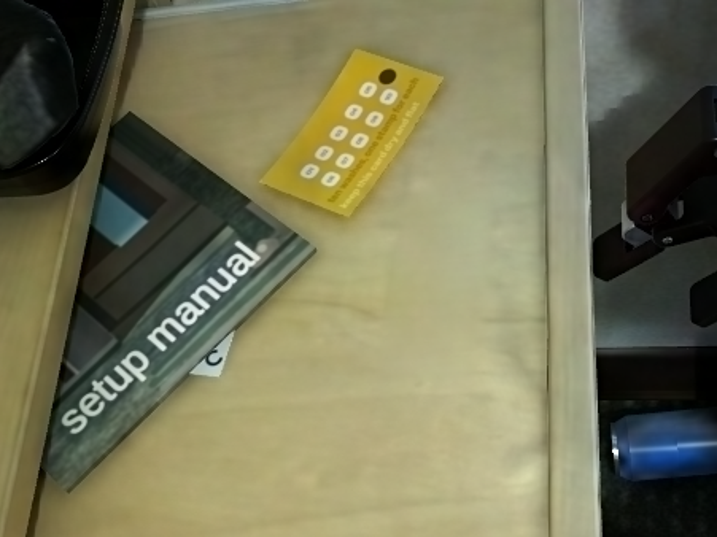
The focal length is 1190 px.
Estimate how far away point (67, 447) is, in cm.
51.8
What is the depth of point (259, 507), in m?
0.492
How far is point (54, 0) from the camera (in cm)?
59.1
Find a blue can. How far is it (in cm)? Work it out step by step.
Location: (665, 455)
Endpoints: (672, 411), (679, 476)
Span in pixels = √((679 − 672)² + (476 − 411)²) = 65 px
Physical span ≈ 6.4 cm
Distance = focal length × physical span ÷ span in pixels = 1190 × 6.4 ÷ 65 = 117.2 cm
